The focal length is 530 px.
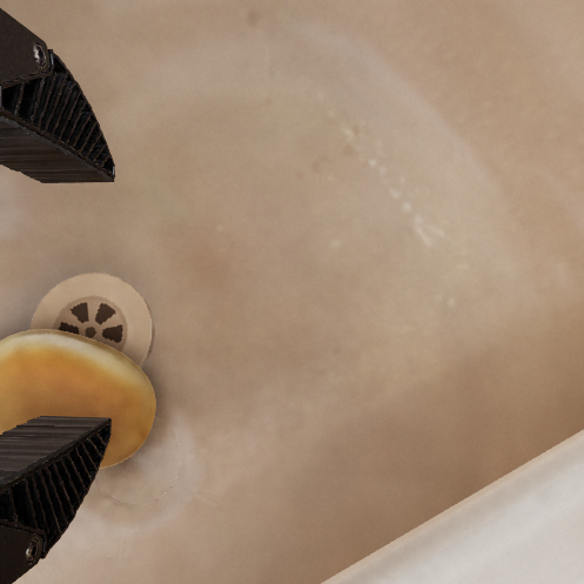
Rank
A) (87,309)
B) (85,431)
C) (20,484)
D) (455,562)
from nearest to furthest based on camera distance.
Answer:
1. (455,562)
2. (20,484)
3. (85,431)
4. (87,309)

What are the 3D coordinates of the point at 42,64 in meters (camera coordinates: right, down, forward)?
(-0.065, -0.060, 0.138)

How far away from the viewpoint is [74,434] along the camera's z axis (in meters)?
0.16

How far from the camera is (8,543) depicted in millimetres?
126

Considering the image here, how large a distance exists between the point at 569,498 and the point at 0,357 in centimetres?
22.4

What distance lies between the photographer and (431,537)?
7.5 cm

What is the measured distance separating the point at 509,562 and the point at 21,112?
14.2 centimetres

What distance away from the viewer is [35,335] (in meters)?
0.23

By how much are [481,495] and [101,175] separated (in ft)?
0.48

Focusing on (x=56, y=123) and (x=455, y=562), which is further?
(x=56, y=123)

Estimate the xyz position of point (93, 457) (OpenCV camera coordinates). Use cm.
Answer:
(-6.4, 5.3, 17.2)

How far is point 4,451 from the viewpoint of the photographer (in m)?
0.14

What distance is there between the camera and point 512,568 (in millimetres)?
71

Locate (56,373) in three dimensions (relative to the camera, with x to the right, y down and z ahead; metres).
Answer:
(-0.099, 0.034, 0.225)

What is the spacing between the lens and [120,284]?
24.9 centimetres

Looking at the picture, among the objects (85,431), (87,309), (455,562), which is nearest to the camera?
(455,562)

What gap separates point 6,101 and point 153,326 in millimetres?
136

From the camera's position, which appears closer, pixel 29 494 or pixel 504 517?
pixel 504 517

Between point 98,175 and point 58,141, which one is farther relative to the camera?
point 98,175

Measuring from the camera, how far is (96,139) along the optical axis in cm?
16.7

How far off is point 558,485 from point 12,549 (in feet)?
0.40

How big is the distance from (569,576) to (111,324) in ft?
0.70

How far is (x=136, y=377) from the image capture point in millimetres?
230
